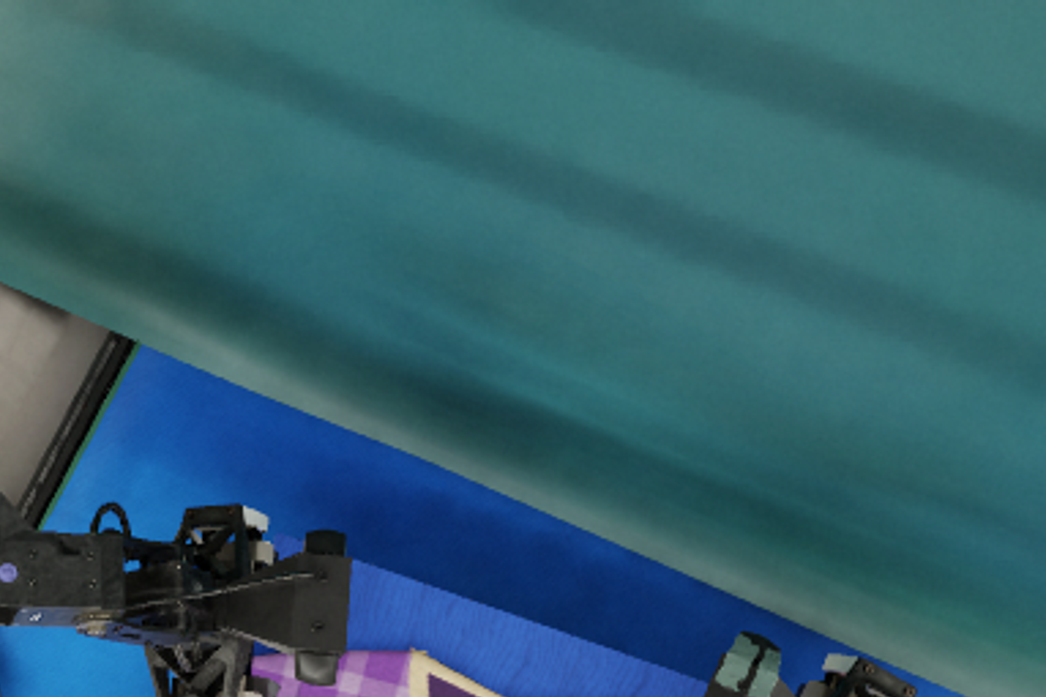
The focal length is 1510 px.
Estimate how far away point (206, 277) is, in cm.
116.9
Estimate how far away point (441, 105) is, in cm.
76.4
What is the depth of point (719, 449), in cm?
102.9
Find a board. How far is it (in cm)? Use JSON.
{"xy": [386, 599], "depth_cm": 106.7}
